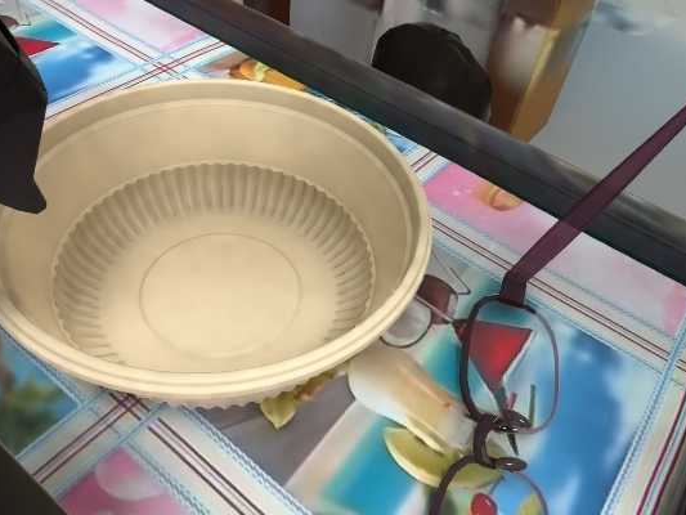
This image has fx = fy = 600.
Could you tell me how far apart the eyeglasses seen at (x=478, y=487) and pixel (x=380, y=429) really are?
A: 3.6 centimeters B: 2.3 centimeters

A: 3.6 centimeters

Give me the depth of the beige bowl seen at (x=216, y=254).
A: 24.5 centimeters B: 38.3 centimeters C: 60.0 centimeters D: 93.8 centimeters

A: 24.5 centimeters

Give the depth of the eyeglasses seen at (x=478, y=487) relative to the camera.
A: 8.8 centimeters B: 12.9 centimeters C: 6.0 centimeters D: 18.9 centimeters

D: 18.9 centimeters

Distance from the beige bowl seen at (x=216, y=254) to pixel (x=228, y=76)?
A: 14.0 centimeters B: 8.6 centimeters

A: 14.0 centimeters

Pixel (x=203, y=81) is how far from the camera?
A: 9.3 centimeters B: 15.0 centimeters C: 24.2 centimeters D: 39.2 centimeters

C: 24.2 centimeters

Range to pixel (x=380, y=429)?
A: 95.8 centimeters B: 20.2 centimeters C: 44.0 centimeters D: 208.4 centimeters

B: 20.2 centimeters

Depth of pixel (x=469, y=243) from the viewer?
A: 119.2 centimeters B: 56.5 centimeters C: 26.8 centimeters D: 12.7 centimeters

C: 26.8 centimeters

